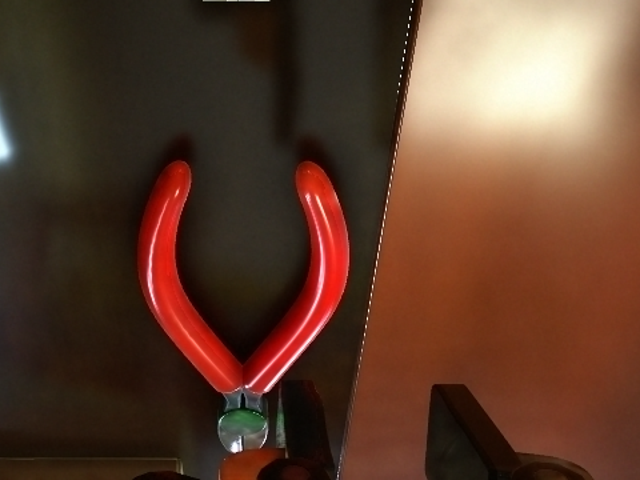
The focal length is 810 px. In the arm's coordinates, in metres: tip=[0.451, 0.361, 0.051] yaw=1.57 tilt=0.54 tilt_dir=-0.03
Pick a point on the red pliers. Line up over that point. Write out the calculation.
Red pliers: pixel (168, 190)
Going straight down, the gripper lands at: (348, 256)
Offset right in the picture ≈ -0.044 m
Offset up in the picture ≈ 0.028 m
Picture right, in the arm's axes = (cos(yaw), sin(yaw)) = (cos(1.57), sin(1.57)) = (0.001, 1.000)
Picture up, in the arm's axes = (-sin(yaw), cos(yaw)) = (-1.000, 0.001)
Move = offset right * picture right + offset up * picture up = -0.044 * (0.001, 1.000) + 0.028 * (-1.000, 0.001) = (-0.028, -0.044) m
New position = tip + move = (0.451, 0.361) + (-0.028, -0.044) = (0.423, 0.317) m
Length of the move = sqrt((-0.028)^2 + (-0.044)^2) = 0.052 m
Already lined up (within 0.02 m)? 0.052 >= 0.02, so no
